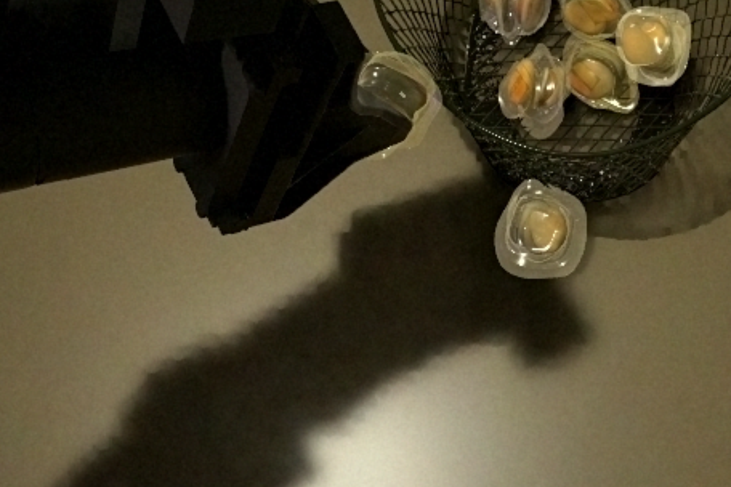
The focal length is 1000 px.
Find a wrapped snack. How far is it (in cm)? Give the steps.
Location: (541, 221)
Edge pixels: (526, 278), (557, 187)
Size in pixels = sqrt((557 - 526)^2 + (278 - 187)^2) = 96 px
True size: about 5.3 cm
Distance from the camera = focal length * true size / size in pixels = 1000 * 5.3 / 96 = 55.2 cm
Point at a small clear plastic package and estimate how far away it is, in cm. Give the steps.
Location: (537, 106)
Edge pixels: (512, 118), (564, 65)
Size in pixels = sqrt((564 - 512)^2 + (118 - 65)^2) = 74 px
True size: about 4.1 cm
Distance from the camera = focal length * true size / size in pixels = 1000 * 4.1 / 74 = 55.4 cm
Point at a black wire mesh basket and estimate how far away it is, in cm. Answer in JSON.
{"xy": [491, 119], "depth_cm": 57.6}
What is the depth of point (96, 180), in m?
0.580
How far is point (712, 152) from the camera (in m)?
0.568
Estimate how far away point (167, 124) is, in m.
0.308
